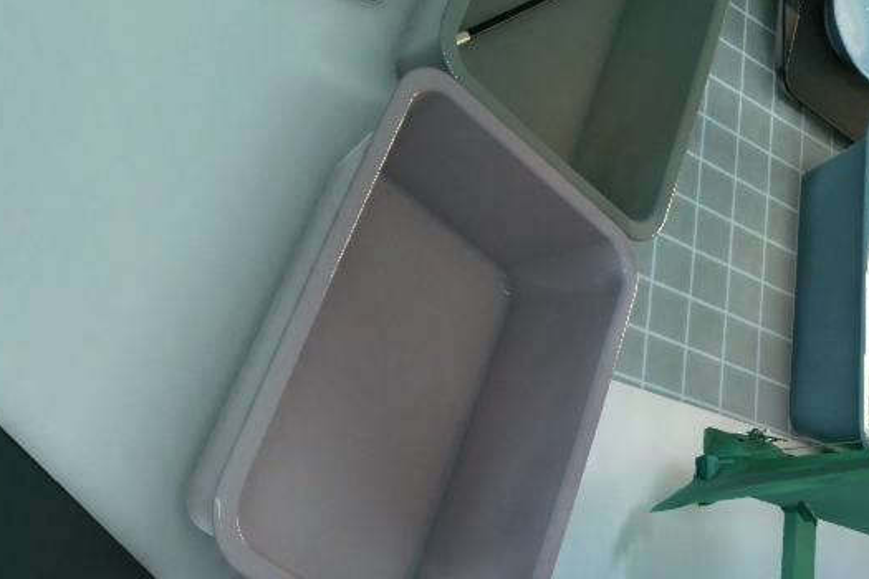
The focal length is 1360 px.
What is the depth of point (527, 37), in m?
1.003
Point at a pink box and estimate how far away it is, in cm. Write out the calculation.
Location: (424, 343)
Opposite edges: (276, 293), (592, 439)
Size in pixels = sqrt((592 - 276)**2 + (439 - 293)**2) = 348 px
True size ~ 21.5 cm
Depth = focal length * true size / size in pixels = 1360 * 21.5 / 348 = 84.0 cm
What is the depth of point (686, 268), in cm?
109.4
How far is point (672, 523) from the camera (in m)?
1.023
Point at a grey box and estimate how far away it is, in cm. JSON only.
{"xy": [629, 134], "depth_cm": 99.4}
